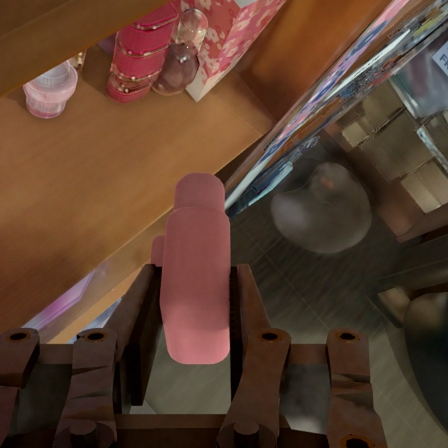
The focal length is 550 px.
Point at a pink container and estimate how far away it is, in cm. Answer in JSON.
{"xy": [194, 312], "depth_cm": 18.8}
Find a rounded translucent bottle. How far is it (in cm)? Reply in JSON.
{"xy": [174, 76], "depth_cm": 49.3}
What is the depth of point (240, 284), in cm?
18.6
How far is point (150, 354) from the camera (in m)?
0.168
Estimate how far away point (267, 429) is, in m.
0.098
